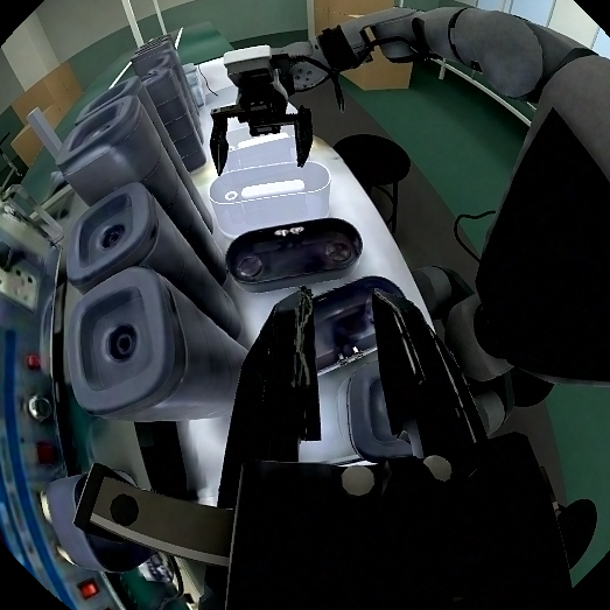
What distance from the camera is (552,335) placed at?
14.7 cm

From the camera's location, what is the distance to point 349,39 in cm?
20.7

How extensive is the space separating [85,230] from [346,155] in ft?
3.05

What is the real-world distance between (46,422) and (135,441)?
102 millimetres

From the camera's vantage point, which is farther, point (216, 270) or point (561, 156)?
point (216, 270)

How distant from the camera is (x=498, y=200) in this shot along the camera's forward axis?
135.9cm

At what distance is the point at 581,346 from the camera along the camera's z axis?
0.369 feet

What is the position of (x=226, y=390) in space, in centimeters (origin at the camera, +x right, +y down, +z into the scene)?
(-5.5, 6.1, 18.2)

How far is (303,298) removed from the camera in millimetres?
87

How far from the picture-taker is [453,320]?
373mm

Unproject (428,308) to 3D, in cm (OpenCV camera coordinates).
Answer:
(20.4, 0.7, 41.9)

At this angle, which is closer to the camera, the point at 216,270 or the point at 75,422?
the point at 75,422

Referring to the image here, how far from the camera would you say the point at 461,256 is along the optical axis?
3.973 feet

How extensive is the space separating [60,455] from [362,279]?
0.39 meters

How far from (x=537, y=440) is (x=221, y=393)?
56.29 inches

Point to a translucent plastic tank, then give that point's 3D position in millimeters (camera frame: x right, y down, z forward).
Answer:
[256, 210], at (-64, -122, 336)

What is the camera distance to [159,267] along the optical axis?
16.1cm
